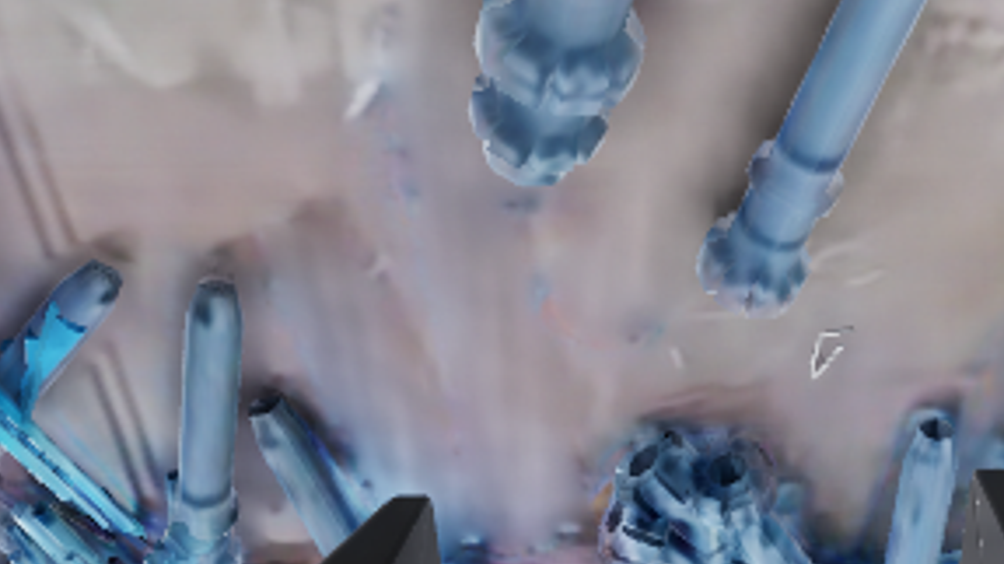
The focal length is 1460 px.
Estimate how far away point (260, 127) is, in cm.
23.9
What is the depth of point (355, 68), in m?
0.227
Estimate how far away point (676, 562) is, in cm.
29.8
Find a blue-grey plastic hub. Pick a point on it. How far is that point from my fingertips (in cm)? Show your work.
Where the fingertips would meet: pixel (699, 541), depth ≈ 11.6 cm
Blue-grey plastic hub: pixel (575, 50), depth ≈ 19.5 cm
Ahead = object depth − fingertip depth = 19.5 − 11.6 = 7.9 cm
Right of the fingertips ≈ -1.8 cm
Down from the fingertips ≈ -5.0 cm
Distance = √(ahead² + right² + down²) = √(7.9² + (-1.8)² + (-5.0)²) = 9.5 cm
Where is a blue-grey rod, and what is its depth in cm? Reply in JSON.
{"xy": [795, 159], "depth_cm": 21.7}
